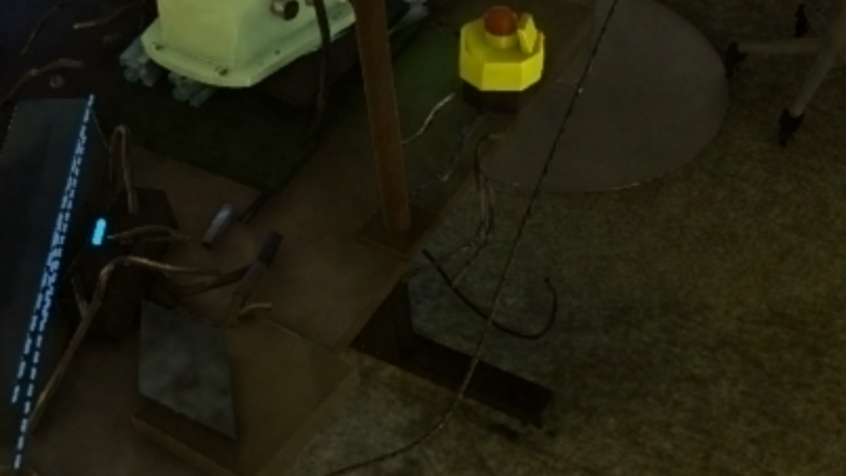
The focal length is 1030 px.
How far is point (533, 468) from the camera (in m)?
1.679
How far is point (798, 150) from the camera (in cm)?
217.7
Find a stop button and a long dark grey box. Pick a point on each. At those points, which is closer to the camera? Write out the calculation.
Stop button: pixel (508, 70), depth ≈ 101.4 cm
Long dark grey box: pixel (22, 352), depth ≈ 77.1 cm
Depths: 77.1 < 101.4
Closer: long dark grey box
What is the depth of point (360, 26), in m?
0.764
